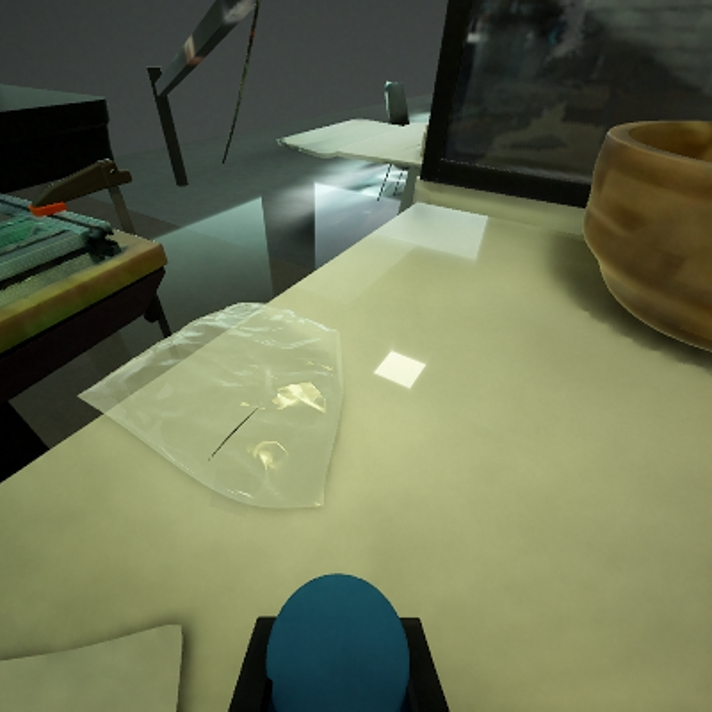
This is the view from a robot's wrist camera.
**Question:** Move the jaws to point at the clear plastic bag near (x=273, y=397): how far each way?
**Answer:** left 40 mm / up 44 mm

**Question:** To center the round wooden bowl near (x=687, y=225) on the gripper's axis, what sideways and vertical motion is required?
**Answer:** right 247 mm / up 163 mm

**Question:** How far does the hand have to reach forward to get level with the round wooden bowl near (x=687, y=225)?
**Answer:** around 167 mm

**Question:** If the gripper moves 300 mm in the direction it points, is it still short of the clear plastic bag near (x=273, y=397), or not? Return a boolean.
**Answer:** false

